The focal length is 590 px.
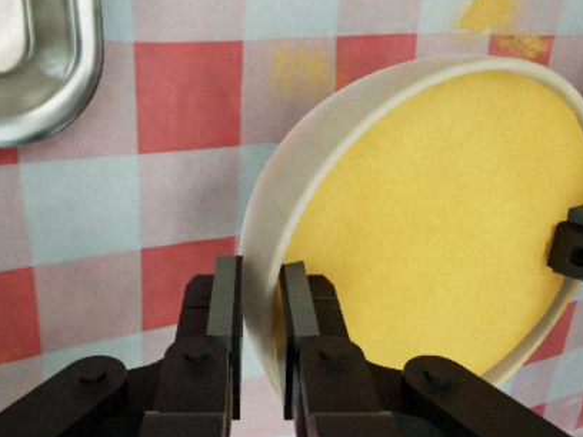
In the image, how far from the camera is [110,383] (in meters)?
0.10

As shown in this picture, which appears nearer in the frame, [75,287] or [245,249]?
[245,249]

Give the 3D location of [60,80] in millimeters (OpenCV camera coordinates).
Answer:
(-70, -42, 174)

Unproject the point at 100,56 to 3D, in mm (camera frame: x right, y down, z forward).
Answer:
(-57, -49, 174)

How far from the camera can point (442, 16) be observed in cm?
25.4

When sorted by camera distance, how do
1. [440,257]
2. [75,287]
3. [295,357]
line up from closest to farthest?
[295,357], [440,257], [75,287]

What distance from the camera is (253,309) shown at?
0.476 feet

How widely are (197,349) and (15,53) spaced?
0.12 metres

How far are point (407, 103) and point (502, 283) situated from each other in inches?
2.88

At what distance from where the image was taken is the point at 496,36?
272 mm

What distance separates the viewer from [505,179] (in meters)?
0.17

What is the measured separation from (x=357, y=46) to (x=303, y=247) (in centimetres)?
12.2

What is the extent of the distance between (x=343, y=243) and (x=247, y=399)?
0.16 metres

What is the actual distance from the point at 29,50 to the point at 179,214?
0.262 ft

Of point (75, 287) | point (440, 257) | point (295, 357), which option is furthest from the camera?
point (75, 287)

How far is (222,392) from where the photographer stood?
0.10 metres

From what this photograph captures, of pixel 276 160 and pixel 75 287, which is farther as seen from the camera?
pixel 75 287

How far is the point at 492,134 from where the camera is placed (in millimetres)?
162

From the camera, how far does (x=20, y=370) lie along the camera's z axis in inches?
8.68

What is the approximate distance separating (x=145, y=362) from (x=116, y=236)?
62 millimetres

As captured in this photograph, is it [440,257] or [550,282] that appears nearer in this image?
[440,257]

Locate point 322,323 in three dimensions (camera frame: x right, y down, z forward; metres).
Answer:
(0.007, 0.023, 0.129)

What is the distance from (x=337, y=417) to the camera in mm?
89
